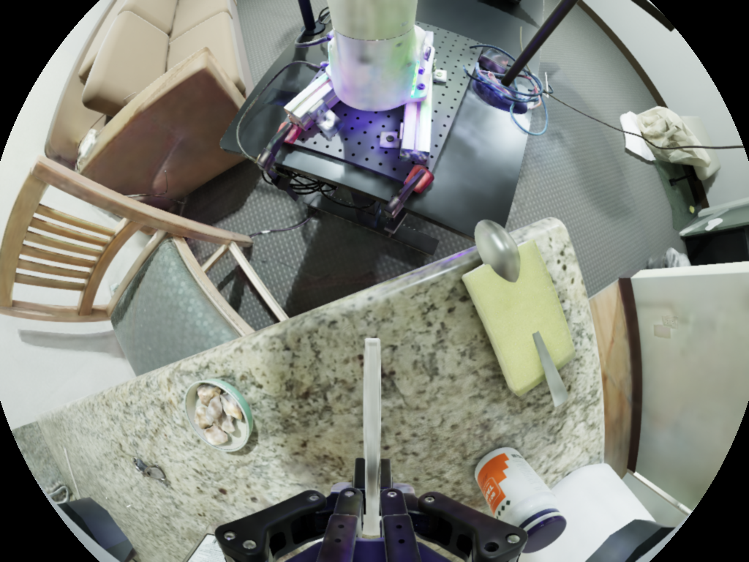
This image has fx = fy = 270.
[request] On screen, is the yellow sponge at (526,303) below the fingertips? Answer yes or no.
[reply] No.
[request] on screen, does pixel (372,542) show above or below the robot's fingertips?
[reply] Below.
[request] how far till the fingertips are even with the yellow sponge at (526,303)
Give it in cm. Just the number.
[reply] 3.0
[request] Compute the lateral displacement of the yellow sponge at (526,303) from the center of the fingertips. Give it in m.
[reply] right by 0.122
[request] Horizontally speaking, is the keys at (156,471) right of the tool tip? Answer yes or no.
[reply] No.
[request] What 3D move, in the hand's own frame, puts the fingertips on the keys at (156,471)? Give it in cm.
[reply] left by 28.2, down by 11.5, forward by 7.1
